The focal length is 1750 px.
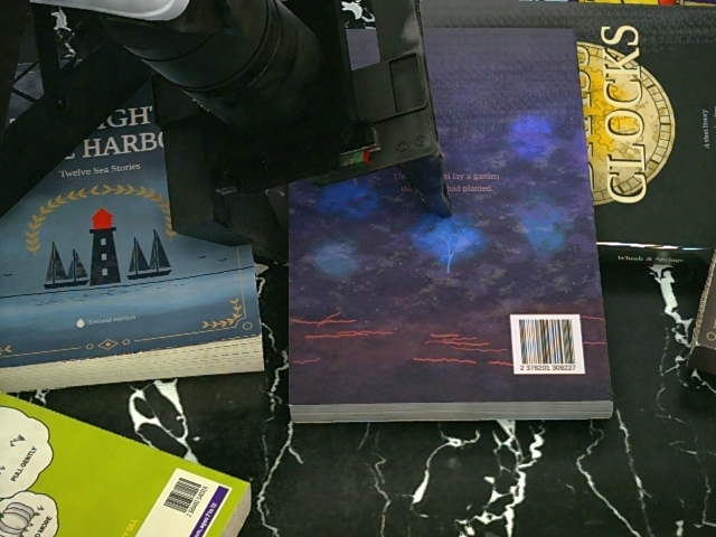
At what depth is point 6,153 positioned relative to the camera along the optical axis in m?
0.847

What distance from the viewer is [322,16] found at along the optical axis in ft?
2.610

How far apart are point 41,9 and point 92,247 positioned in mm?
119

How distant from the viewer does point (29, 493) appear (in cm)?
75.8

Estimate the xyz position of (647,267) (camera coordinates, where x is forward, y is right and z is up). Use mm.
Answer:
(894, 148, 0)

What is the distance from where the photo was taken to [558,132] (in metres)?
0.884

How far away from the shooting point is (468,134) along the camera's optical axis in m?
0.882

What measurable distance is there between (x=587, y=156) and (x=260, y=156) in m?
0.183

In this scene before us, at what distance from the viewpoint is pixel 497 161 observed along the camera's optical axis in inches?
34.40

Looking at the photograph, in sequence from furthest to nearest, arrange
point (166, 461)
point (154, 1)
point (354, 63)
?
point (354, 63) > point (166, 461) > point (154, 1)

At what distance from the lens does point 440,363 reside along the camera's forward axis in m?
0.816

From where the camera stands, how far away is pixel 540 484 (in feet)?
2.634

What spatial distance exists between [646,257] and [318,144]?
0.196 m

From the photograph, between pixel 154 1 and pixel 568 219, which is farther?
pixel 568 219

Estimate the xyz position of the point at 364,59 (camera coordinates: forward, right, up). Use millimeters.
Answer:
(905, 3, 108)

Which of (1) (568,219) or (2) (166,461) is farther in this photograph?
(1) (568,219)

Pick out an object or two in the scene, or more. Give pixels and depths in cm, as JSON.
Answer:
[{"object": "black wire dish rack", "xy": [99, 75], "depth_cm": 89.1}]
